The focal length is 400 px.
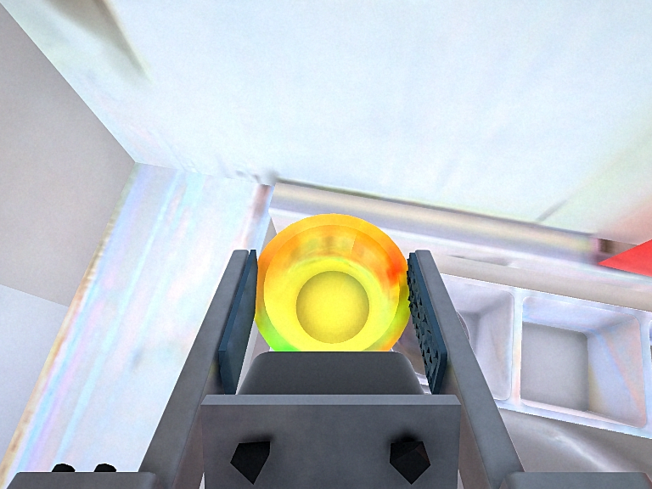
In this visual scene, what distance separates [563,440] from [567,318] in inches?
8.94

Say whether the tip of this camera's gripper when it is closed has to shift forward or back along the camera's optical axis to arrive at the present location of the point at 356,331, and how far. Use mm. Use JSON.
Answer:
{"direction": "forward", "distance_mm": 26}

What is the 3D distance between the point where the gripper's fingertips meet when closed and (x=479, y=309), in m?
0.154

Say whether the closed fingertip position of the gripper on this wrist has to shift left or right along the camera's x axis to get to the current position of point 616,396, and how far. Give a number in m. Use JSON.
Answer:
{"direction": "right", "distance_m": 0.171}

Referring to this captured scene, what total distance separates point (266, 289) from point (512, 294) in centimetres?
15.7

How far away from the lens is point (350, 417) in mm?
41

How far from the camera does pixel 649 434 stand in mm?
209

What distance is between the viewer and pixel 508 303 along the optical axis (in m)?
0.241

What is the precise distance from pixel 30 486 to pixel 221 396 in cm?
5.8

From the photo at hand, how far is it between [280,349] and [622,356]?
216 millimetres

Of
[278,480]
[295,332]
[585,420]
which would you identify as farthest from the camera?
[585,420]

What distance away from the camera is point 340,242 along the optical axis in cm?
17.0

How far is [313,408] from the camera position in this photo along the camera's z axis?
0.135ft

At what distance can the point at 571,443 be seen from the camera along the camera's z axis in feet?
1.309

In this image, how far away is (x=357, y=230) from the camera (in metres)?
0.163

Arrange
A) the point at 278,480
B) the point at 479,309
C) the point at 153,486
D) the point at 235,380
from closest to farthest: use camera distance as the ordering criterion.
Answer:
the point at 278,480 < the point at 153,486 < the point at 235,380 < the point at 479,309

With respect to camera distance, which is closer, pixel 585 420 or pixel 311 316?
pixel 311 316

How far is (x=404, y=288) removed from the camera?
15.5 centimetres

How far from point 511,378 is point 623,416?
0.072 meters

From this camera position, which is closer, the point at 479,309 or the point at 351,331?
the point at 351,331

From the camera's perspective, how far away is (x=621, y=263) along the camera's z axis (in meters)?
0.218

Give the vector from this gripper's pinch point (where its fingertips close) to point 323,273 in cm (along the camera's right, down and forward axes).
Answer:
(-0.3, 0.4, 3.6)

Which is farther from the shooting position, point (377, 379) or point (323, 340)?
point (323, 340)

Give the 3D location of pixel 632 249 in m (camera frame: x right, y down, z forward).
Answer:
(0.158, 0.003, 0.202)

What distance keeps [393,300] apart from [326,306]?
4.5 centimetres

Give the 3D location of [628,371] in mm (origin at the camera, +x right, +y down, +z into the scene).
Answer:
(178, 75, 230)

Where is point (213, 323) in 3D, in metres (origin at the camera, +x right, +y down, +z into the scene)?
(-0.034, 0.024, 0.121)
